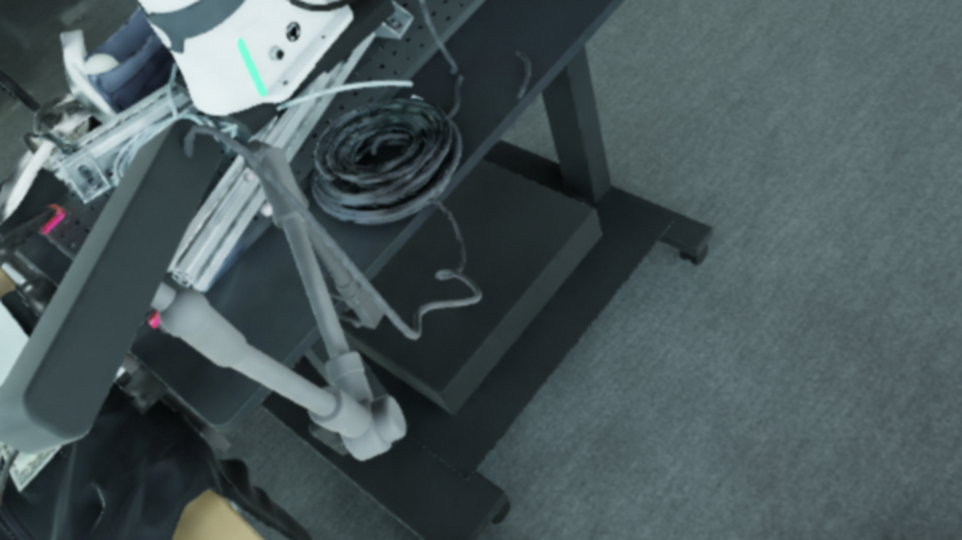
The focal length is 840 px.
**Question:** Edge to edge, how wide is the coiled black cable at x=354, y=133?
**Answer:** 15.9 cm

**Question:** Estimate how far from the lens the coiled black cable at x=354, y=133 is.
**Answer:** 96.9 cm

